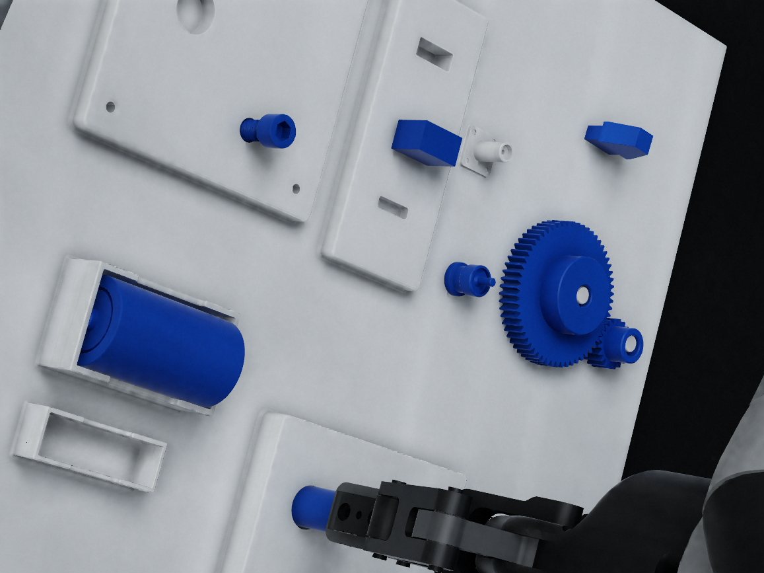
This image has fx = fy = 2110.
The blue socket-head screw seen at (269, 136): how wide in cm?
1.2 centimetres.
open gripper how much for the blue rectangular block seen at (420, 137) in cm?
2.7 centimetres.
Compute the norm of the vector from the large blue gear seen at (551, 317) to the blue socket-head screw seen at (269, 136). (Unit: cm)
18.3 centimetres.
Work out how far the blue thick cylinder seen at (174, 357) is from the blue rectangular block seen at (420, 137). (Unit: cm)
14.7 centimetres.
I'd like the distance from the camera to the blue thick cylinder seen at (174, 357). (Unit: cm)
73.2 centimetres.
